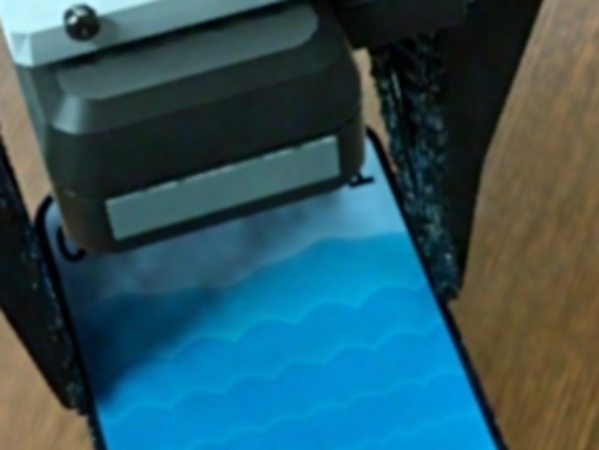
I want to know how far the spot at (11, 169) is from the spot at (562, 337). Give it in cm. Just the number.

16.6

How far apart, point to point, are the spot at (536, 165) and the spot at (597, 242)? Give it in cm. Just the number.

2.9

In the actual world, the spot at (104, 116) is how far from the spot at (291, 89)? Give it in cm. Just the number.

2.3

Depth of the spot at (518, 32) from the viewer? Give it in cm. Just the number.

26.2

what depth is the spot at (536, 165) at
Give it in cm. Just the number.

42.0

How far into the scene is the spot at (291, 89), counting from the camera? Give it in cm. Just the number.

18.6

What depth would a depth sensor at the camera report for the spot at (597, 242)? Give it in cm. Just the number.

40.8

